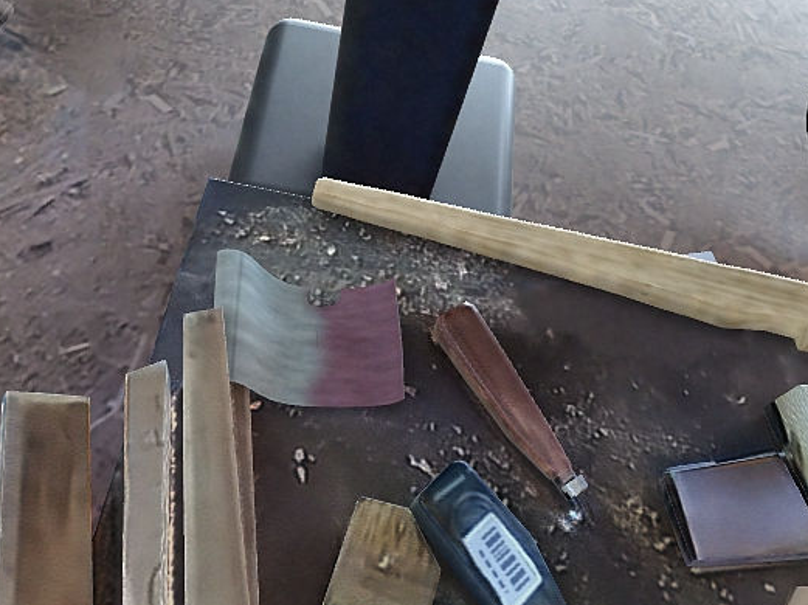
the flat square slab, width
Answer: 66 millimeters
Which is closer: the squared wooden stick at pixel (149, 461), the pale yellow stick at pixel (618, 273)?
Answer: the squared wooden stick
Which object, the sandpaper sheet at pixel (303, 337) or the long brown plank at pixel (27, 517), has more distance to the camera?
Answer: the sandpaper sheet
